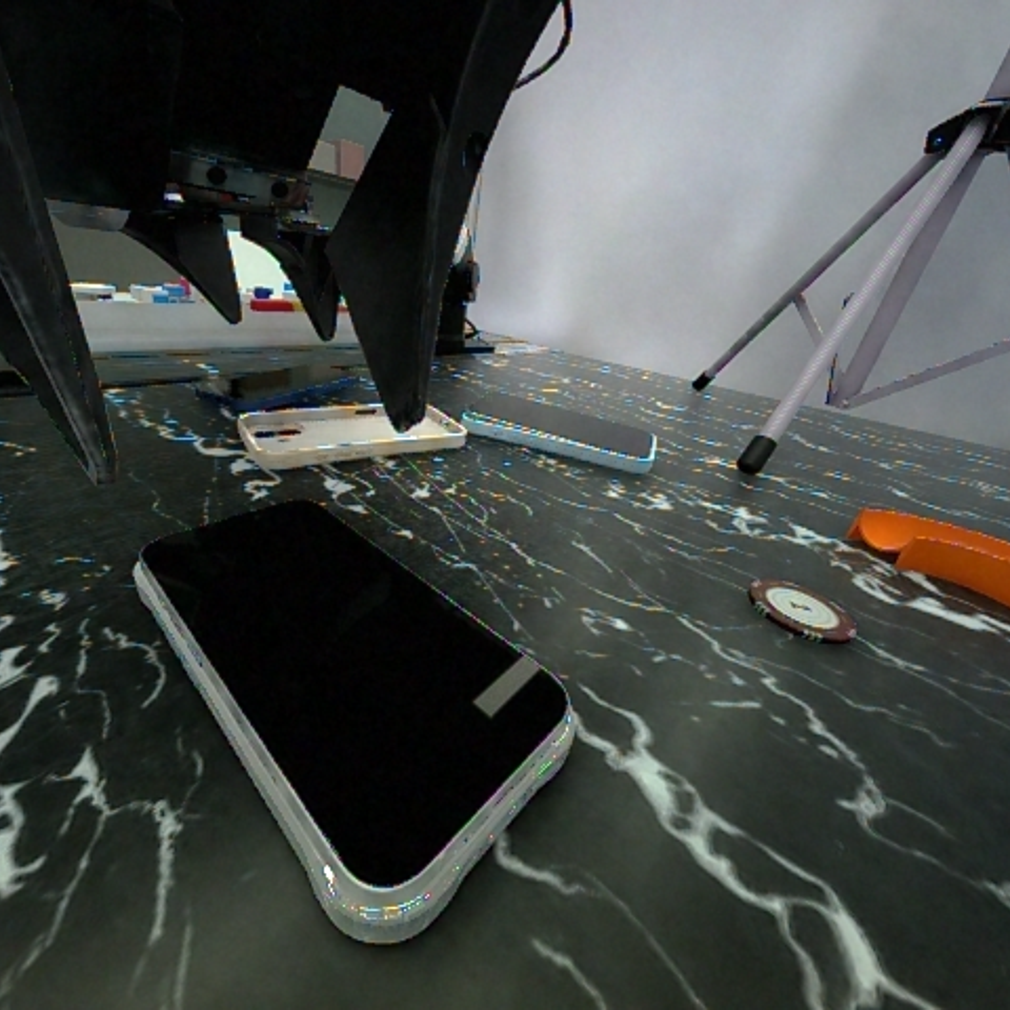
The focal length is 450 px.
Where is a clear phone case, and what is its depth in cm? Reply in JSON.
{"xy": [371, 931], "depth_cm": 8.4}
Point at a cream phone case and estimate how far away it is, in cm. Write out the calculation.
Location: (341, 426)
Edge pixels: (244, 442), (464, 427)
Size in the image = √((464 - 244)² + (442 - 427)²) = 221 px
Physical size ≈ 15.8 cm
Distance = focal length · physical size / size in the image = 450 · 15.8 / 221 = 32.2 cm
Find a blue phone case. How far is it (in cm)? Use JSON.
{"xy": [628, 461], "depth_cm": 32.5}
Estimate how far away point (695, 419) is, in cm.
49.7
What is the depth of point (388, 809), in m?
0.094
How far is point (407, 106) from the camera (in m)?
0.124
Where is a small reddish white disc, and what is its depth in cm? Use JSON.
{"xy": [800, 609], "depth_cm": 19.6}
